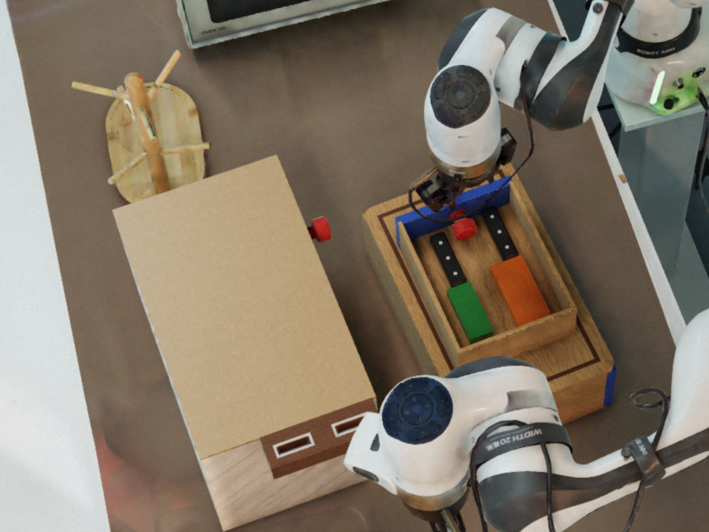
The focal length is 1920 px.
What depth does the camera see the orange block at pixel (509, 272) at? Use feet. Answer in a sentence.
From the lens, the orange block at pixel (509, 272) is about 8.2 feet away.

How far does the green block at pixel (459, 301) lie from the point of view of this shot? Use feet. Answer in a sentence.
The distance between the lens and the green block at pixel (459, 301) is 8.2 feet.

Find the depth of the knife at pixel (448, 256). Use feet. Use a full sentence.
The distance from the camera to the knife at pixel (448, 256) comes out to 8.3 feet.

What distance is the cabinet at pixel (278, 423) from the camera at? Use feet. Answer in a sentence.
The cabinet at pixel (278, 423) lies at roughly 7.6 feet from the camera.

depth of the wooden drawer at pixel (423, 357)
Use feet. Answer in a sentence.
From where the picture was taken, the wooden drawer at pixel (423, 357) is about 8.4 feet away.

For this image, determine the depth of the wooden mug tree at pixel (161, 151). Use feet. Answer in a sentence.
In camera coordinates, the wooden mug tree at pixel (161, 151) has a depth of 8.8 feet.

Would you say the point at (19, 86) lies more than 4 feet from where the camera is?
yes

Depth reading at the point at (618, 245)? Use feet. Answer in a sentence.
The point at (618, 245) appears at a camera distance of 8.9 feet.

